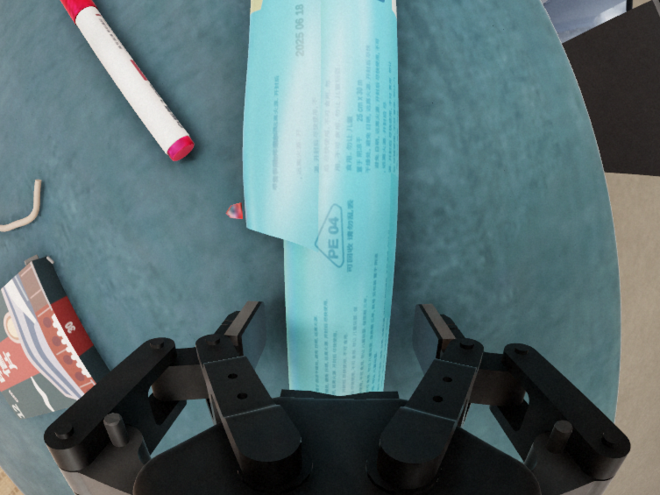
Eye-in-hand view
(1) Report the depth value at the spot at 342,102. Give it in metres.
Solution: 0.106 metres
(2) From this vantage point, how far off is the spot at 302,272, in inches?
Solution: 4.8 inches
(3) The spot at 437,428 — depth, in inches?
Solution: 2.3 inches
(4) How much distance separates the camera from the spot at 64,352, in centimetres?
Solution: 16.3 centimetres
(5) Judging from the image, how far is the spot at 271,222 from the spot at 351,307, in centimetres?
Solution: 4.2 centimetres
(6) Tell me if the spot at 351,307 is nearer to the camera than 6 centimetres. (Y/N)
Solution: N
